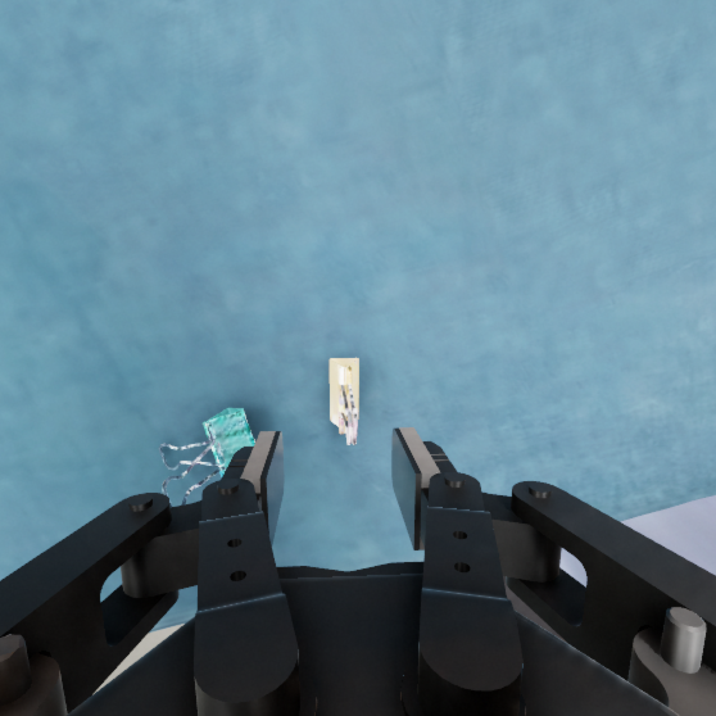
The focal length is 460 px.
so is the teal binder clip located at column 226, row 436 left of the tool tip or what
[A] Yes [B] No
A
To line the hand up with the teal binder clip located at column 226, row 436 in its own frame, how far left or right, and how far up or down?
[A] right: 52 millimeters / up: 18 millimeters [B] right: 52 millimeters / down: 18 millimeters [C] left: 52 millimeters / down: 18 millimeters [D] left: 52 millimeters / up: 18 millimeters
C
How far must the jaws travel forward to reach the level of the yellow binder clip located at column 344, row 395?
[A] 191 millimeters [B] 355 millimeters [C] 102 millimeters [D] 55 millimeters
D
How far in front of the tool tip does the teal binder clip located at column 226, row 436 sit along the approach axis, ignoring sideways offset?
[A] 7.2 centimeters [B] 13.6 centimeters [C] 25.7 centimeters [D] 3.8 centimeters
A
